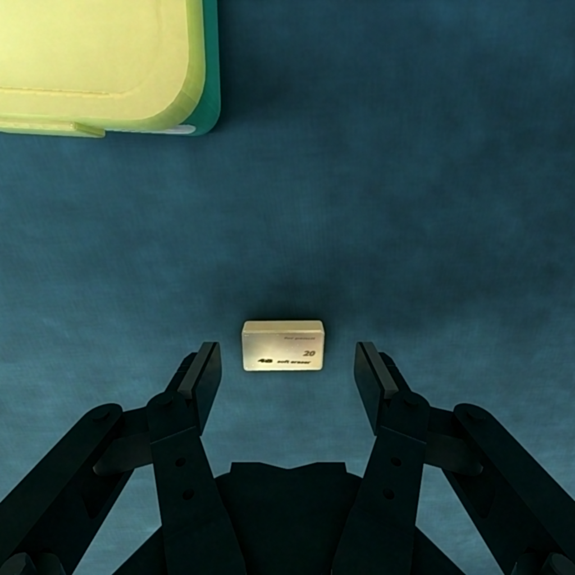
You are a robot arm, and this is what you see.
From where the picture was taken, the small cream eraser block is about 15.3 centimetres away.
To fit around the small cream eraser block, the fingers should spread 2.7 centimetres.
The longest measurement of the small cream eraser block is around 4.3 centimetres.
